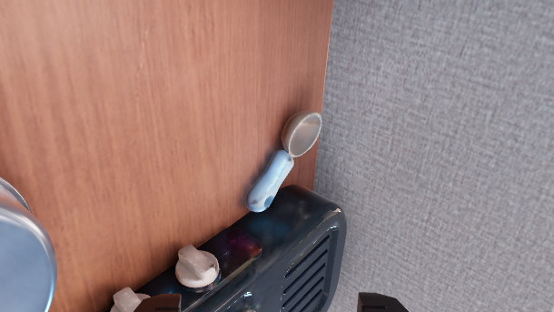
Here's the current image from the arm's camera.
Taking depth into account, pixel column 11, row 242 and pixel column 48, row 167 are 2 in apart.
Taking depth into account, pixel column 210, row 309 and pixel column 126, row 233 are 3 in apart.
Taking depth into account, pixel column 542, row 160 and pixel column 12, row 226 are 12 in apart.
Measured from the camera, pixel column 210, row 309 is 11 in away.
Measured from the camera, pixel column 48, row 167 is 8 in away.
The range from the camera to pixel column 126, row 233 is 10 in.
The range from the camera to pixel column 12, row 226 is 6 in.
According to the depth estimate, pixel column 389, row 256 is 16 in from the camera.
